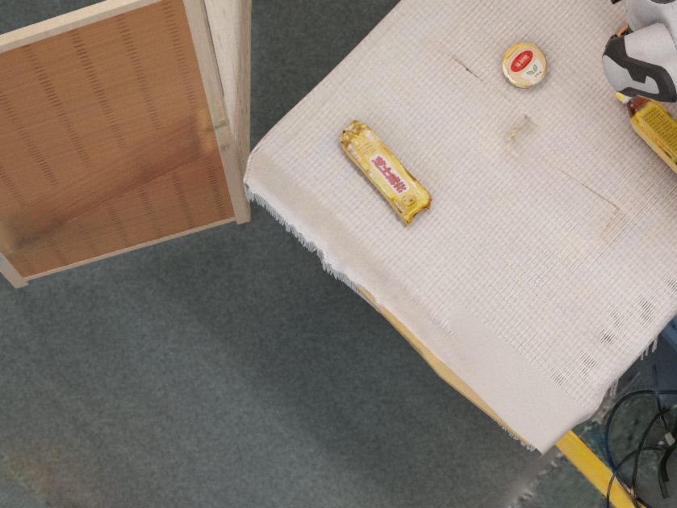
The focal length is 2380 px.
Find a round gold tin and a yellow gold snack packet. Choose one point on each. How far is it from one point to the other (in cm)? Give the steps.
Round gold tin: pixel (515, 67), depth ≈ 417.8 cm
Yellow gold snack packet: pixel (373, 162), depth ≈ 412.4 cm
Offset in the image plane ≈ 30.1 cm
Depth offset = 417.8 - 412.4 = 5.4 cm
Total distance = √(offset in the image plane² + depth offset²) = √(30.1² + 5.4²) = 30.6 cm
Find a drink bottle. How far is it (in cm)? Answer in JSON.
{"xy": [657, 132], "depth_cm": 412.8}
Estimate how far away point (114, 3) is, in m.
3.228
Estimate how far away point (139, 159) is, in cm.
412.1
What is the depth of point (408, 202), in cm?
411.3
